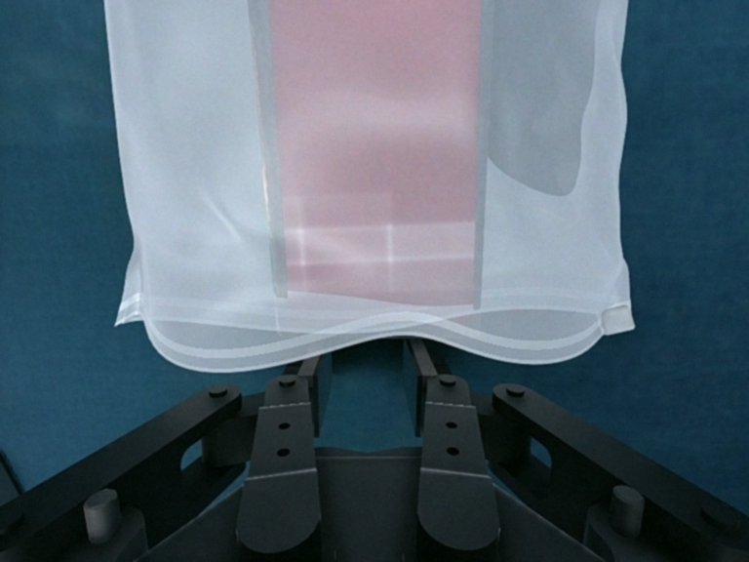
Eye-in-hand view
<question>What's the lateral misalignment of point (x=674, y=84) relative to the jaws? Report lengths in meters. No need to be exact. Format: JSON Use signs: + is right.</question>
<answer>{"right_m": 0.12}</answer>
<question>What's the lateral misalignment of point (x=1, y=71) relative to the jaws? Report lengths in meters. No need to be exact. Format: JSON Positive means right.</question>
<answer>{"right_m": -0.13}</answer>
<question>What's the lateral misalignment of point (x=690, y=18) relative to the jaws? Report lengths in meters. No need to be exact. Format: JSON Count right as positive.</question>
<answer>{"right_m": 0.12}</answer>
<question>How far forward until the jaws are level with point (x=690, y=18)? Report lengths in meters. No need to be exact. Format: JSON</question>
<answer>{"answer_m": 0.01}</answer>
